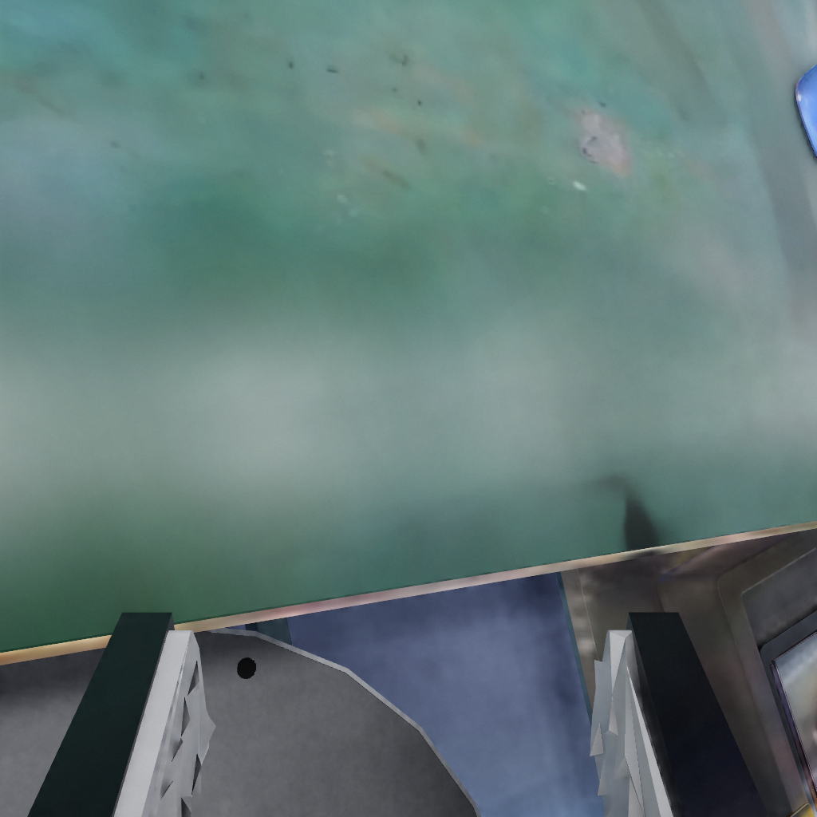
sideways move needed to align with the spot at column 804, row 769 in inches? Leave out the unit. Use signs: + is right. 7.2
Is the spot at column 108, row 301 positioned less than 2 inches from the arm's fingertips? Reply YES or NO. NO
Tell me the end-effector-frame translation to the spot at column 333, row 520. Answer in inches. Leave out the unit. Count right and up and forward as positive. [-0.5, -1.8, 3.3]
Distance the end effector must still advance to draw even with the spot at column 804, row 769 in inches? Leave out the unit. 9.3
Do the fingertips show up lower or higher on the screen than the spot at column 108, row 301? lower
